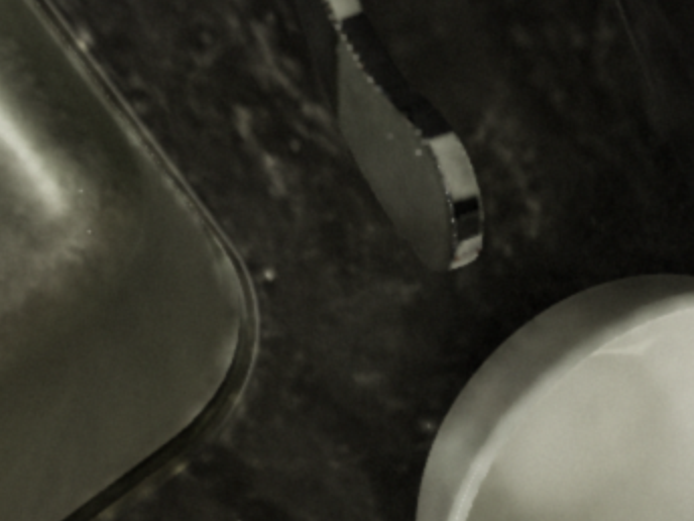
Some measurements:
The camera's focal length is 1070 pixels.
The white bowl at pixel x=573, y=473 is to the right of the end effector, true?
yes
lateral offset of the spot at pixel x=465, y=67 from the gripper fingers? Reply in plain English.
0.6 centimetres to the left, approximately.
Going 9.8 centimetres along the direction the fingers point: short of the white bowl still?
yes
